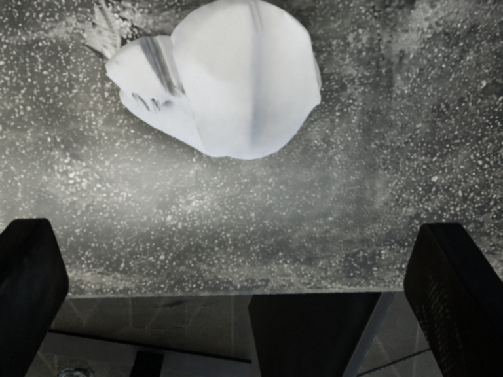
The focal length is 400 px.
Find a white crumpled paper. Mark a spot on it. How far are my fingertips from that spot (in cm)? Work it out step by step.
Where the fingertips would meet: pixel (238, 223), depth: about 10.0 cm
White crumpled paper: pixel (271, 84), depth: about 18.6 cm
Ahead = object depth - fingertip depth = 18.6 - 10.0 = 8.6 cm
Right of the fingertips: about 1.3 cm
Down from the fingertips: about -5.7 cm
Straight-line distance = sqrt(ahead^2 + right^2 + down^2) = sqrt(8.6^2 + 1.3^2 + (-5.7)^2) = 10.4 cm
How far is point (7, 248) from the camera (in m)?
0.075
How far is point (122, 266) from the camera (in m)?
0.314
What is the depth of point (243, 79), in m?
0.169
